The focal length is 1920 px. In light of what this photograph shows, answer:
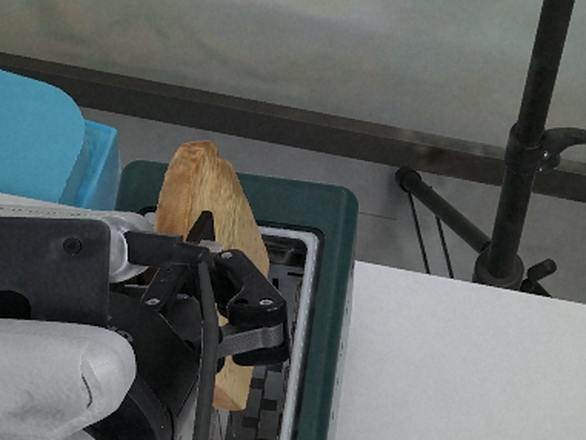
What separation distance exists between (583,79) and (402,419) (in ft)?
1.987

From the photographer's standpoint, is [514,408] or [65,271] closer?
[65,271]

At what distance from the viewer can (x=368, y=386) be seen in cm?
114.2

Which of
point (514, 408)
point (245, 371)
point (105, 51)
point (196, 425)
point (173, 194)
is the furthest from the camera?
point (105, 51)

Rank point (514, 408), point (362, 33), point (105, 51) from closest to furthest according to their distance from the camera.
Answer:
point (514, 408)
point (362, 33)
point (105, 51)

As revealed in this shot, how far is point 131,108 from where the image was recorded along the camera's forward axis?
183.3 cm

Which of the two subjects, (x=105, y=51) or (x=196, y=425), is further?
(x=105, y=51)

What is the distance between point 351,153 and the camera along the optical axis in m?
1.820

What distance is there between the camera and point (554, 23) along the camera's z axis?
1.161 meters

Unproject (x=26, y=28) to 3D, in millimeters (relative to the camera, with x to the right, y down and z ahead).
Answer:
(-245, -176, 1772)

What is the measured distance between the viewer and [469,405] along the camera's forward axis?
1.137 m

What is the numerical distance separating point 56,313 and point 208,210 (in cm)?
23.7

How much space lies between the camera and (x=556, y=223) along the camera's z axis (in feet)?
5.907

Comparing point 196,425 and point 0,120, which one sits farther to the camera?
point 0,120

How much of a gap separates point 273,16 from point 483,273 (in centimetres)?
34.6

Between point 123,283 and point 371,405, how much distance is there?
0.362m

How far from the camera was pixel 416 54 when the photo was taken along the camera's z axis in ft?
5.503

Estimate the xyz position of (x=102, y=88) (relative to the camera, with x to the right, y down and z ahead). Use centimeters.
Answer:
(-17.9, -12.4, 181.2)

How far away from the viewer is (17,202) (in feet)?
3.923

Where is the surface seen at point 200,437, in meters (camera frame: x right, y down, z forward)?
(-0.030, 0.070, 0.615)

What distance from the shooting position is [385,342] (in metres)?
1.156

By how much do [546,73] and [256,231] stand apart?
0.323 metres

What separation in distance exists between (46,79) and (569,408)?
2.704 feet
